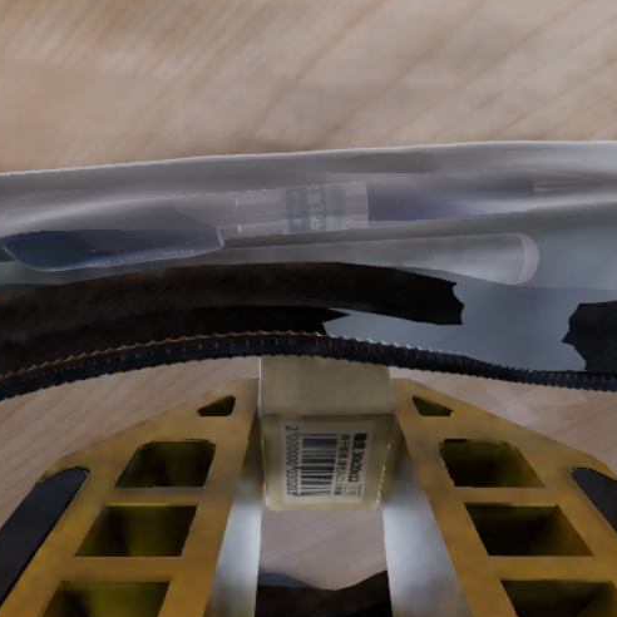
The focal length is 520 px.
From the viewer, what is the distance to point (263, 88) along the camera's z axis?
11.4 centimetres

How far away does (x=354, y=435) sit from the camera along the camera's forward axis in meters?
0.081

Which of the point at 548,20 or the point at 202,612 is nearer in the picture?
the point at 202,612

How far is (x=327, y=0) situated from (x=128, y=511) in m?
0.098

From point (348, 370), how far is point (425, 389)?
0.046ft

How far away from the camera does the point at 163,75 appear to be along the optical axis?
0.111 metres

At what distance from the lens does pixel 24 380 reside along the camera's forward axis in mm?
55

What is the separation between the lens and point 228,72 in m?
0.111

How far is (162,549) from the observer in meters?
0.069

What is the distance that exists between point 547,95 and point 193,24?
0.079m

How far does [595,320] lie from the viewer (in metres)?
0.068

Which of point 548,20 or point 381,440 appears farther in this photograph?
point 548,20

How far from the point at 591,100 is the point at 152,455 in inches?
4.72

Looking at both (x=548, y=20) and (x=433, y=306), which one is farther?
(x=548, y=20)

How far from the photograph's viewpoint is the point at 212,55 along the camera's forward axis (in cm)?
10.9

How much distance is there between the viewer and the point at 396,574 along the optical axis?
82 millimetres

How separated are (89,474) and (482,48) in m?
0.110

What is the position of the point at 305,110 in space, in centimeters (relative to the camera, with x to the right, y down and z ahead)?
(-0.1, -4.5, 11.7)

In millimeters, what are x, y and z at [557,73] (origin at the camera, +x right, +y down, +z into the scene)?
(55, -52, 115)

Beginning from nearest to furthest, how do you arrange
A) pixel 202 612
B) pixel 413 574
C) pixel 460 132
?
pixel 202 612, pixel 413 574, pixel 460 132

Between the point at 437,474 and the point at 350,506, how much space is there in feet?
0.118

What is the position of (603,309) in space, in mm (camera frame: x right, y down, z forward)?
(39, 0, 68)

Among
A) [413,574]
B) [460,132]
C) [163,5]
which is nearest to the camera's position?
[413,574]
